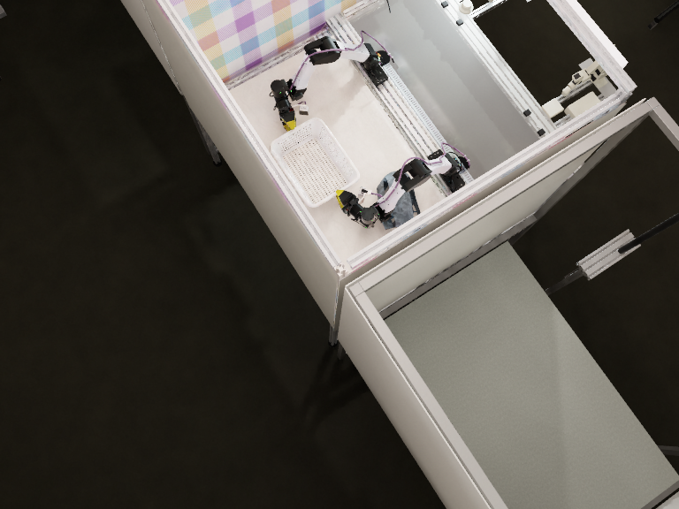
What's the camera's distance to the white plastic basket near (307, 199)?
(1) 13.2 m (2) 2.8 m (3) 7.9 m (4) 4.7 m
(2) 2.8 m

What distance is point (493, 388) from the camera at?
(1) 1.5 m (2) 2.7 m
(2) 2.7 m

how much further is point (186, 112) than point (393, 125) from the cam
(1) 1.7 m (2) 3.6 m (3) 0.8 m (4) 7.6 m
(3) 0.8 m

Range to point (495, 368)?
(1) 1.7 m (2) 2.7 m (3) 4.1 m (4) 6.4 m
(2) 2.7 m

